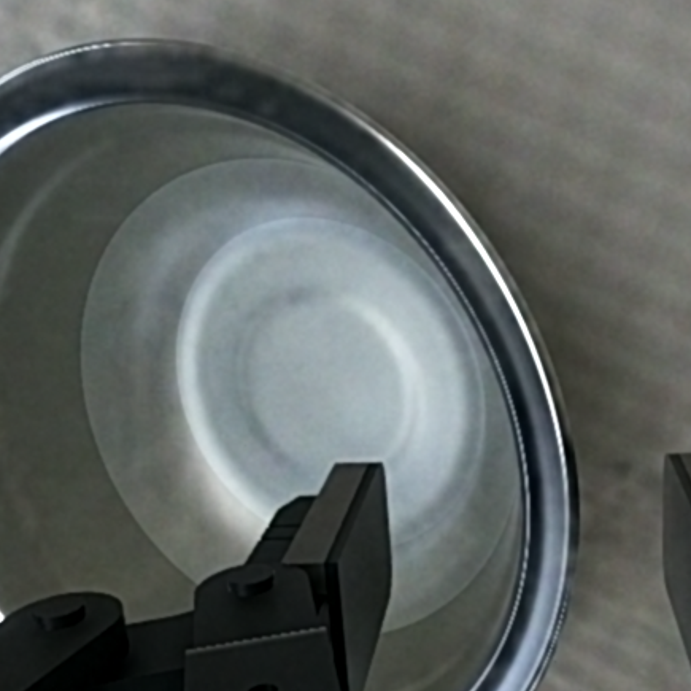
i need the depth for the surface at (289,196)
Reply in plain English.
20.7cm or so.

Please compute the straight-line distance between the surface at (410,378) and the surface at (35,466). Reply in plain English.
Around 7.8cm.

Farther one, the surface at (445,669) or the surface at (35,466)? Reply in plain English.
The surface at (35,466) sits farther back.

